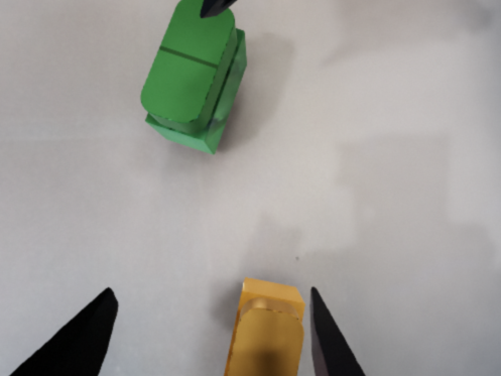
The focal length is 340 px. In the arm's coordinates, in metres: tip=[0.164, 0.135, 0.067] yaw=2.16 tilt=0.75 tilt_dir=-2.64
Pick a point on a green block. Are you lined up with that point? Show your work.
Green block: pixel (192, 60)
Spot straight below the gripper: (232, 263)
Error right in the image ≈ -0.016 m
Error up in the image ≈ 0.097 m
Image right, in the arm's axes = (cos(yaw), sin(yaw)) = (cos(2.16), sin(2.16)) = (-0.556, 0.831)
Image up, in the arm's axes = (-sin(yaw), cos(yaw)) = (-0.831, -0.556)
Move = error right × image right + error up × image up = -0.016 × (-0.556, 0.831) + 0.097 × (-0.831, -0.556) = (-0.072, -0.067) m
Target = tip + move = (0.164, 0.135) + (-0.072, -0.067) = (0.092, 0.068) m
Distance to move = √((-0.072)² + (-0.067)²) = 0.098 m
Lined up (within 0.02 m)? 0.098 ≥ 0.02, so no
